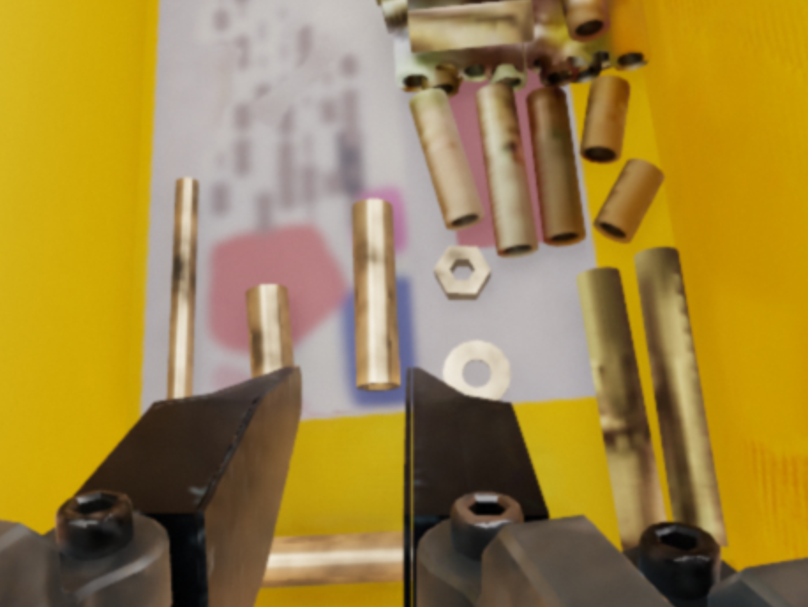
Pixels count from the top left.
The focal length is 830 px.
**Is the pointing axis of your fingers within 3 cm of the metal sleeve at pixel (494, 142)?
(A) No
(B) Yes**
A

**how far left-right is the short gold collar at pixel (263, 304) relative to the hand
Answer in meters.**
Left by 0.020 m

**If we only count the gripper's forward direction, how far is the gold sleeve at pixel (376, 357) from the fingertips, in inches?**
1.0 in

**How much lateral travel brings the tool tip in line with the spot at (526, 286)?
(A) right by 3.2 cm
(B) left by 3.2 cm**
A

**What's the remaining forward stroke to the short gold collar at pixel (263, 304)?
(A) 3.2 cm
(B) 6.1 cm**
A

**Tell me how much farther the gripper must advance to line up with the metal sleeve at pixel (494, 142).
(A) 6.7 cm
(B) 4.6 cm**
B

